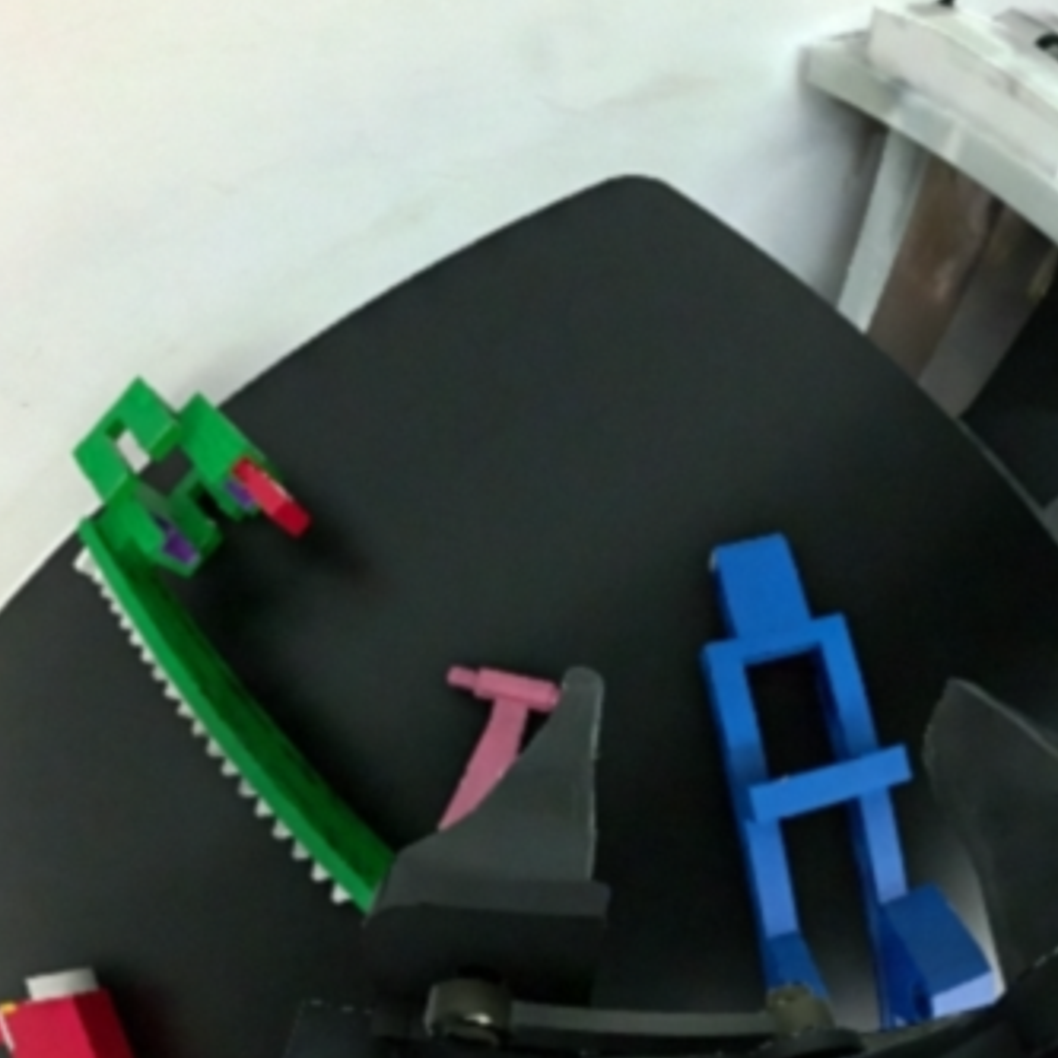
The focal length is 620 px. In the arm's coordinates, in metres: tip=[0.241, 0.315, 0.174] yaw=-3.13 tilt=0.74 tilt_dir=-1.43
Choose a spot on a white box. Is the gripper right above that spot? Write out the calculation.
White box: pixel (1030, 119)
Where the gripper would land: (717, 752)
Offset right in the picture ≈ 0.210 m
Offset up in the picture ≈ 0.326 m
Picture right, in the arm's axes = (cos(yaw), sin(yaw)) = (cos(-3.13), sin(-3.13)) = (-1.000, -0.012)
Picture up, in the arm's axes = (-sin(yaw), cos(yaw)) = (0.012, -1.000)
Move = offset right · picture right + offset up · picture up = 0.210 · (-1.000, -0.012) + 0.326 · (0.012, -1.000) = (-0.206, -0.329) m
Goal = tip + move = (0.241, 0.315) + (-0.206, -0.329) = (0.035, -0.014) m
Length of the move = √((-0.206)² + (-0.329)²) = 0.388 m
Lined up (within 0.02 m)? 0.388 ≥ 0.02, so no
